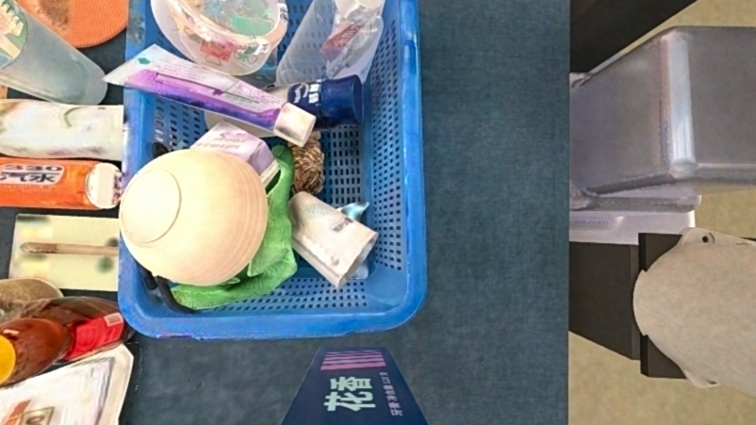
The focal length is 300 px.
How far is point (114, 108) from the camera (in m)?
0.320
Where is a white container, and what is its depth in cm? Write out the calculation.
Position in the image: (327, 251)
Endpoints: (306, 260), (339, 211)
Apparent size = sqrt((339 - 306)^2 + (260 - 211)^2) = 59 px
Real size ≈ 6.1 cm
Distance = focal length * real size / apparent size = 300 * 6.1 / 59 = 31.0 cm
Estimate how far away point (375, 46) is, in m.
0.317
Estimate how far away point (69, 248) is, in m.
0.349
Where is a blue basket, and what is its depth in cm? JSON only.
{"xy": [398, 301], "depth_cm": 26.7}
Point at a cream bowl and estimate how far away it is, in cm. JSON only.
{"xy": [177, 234], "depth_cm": 20.1}
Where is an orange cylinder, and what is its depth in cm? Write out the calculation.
Position in the image: (74, 192)
Endpoints: (41, 207), (43, 159)
Apparent size = sqrt((43 - 41)^2 + (207 - 159)^2) = 48 px
Real size ≈ 5.3 cm
Distance = focal length * real size / apparent size = 300 * 5.3 / 48 = 33.1 cm
